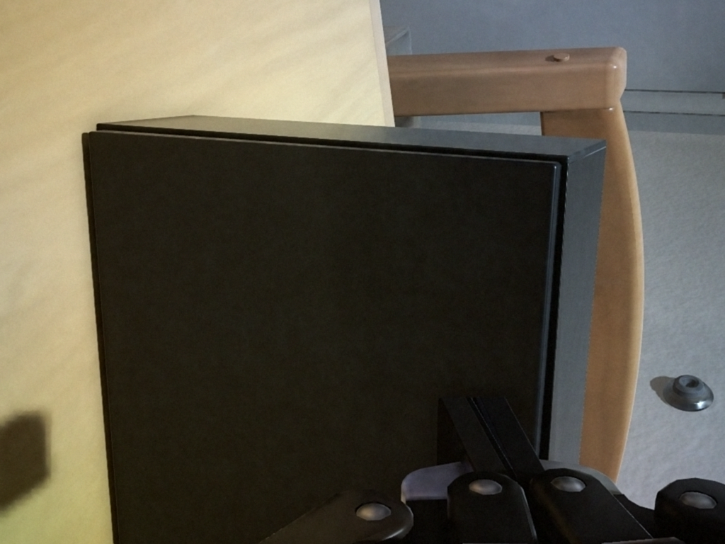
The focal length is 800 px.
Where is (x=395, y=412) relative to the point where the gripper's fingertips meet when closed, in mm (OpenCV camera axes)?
(-14, 2, 43)

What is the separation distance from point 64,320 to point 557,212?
15.1 cm

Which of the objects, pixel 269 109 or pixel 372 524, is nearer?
pixel 372 524

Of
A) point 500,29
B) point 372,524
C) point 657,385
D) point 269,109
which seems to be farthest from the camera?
point 500,29

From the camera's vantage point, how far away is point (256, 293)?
225 millimetres

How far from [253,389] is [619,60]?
359mm

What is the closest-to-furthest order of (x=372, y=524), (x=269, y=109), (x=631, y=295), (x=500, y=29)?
(x=372, y=524) < (x=269, y=109) < (x=631, y=295) < (x=500, y=29)

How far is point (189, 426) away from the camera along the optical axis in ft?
0.815

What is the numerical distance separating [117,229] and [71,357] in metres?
0.043

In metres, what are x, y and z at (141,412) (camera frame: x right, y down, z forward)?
(-0.070, 0.045, 0.256)

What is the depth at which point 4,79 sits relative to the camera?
21.5 centimetres

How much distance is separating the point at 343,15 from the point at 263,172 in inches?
7.25

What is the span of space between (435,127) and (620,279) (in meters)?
1.476

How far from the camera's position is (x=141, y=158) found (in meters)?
0.233

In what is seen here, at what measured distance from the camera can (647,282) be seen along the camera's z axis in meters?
1.352

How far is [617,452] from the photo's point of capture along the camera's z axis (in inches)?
27.61

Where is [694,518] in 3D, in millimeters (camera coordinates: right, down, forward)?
(48, 35, 115)

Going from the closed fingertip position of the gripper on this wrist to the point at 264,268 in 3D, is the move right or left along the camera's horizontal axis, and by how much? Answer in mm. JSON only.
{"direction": "left", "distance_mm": 50}

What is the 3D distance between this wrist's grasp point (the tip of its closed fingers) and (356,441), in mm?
57

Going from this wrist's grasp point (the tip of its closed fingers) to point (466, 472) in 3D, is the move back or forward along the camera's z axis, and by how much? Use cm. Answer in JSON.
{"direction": "back", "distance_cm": 3.1}

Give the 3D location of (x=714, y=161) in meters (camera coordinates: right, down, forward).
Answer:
(0.735, -0.230, 1.676)

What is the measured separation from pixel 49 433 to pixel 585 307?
16.4 cm

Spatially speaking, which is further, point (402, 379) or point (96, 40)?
point (96, 40)

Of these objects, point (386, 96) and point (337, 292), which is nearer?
point (337, 292)

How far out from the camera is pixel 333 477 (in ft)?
0.747

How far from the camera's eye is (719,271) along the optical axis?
134.8 centimetres

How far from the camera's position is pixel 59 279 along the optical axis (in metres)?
0.241
